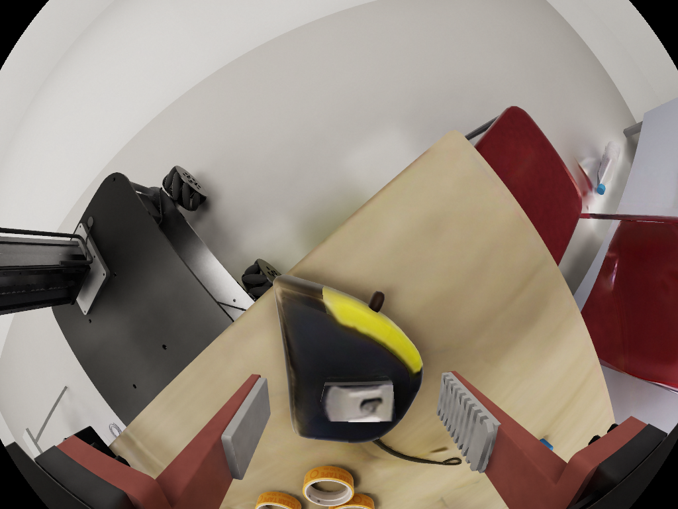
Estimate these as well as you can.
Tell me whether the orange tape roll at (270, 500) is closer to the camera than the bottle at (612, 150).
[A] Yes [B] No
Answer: [A] Yes
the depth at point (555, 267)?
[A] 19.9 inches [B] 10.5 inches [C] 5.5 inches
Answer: [C] 5.5 inches
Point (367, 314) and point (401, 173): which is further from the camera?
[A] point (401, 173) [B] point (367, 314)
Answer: [A] point (401, 173)
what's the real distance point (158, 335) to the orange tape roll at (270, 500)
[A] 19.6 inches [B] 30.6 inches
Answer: [A] 19.6 inches
